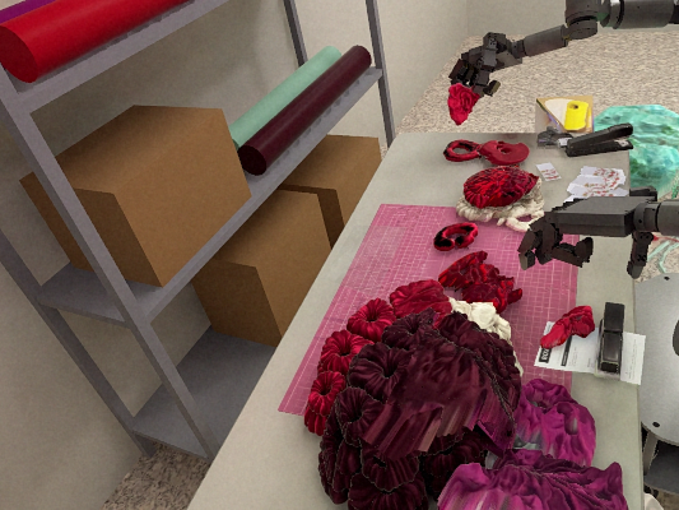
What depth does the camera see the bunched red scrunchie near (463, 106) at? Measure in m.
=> 1.36 m.
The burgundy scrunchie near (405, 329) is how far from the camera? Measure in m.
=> 0.83 m.
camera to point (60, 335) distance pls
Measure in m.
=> 1.44 m.
